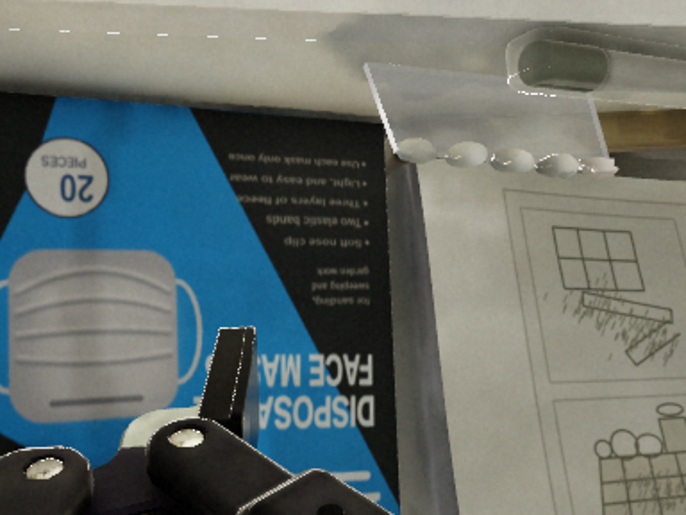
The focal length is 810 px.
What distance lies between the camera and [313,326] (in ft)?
0.847

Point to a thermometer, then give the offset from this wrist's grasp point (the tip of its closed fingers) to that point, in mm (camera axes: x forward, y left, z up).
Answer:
(629,67), offset (35, -48, 66)

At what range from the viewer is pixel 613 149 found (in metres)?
0.285

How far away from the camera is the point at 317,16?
0.188 meters

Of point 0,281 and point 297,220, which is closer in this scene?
point 0,281

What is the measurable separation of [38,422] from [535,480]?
0.496 feet

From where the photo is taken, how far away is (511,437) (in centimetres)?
25.9

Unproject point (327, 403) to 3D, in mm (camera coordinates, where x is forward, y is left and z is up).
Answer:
(258, 5, -46)

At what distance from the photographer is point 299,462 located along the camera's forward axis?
0.252 metres

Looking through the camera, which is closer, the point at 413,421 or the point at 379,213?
the point at 379,213

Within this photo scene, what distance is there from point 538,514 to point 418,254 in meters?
0.092

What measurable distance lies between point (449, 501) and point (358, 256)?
87 millimetres

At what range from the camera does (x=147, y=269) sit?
0.237 m

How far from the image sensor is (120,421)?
23.0cm

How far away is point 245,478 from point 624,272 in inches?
7.97

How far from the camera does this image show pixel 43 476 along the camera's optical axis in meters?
0.105

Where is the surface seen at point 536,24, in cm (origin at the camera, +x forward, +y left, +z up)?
(19.9, -4.7, 5.7)

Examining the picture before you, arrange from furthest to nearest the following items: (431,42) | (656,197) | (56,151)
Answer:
(656,197) → (56,151) → (431,42)
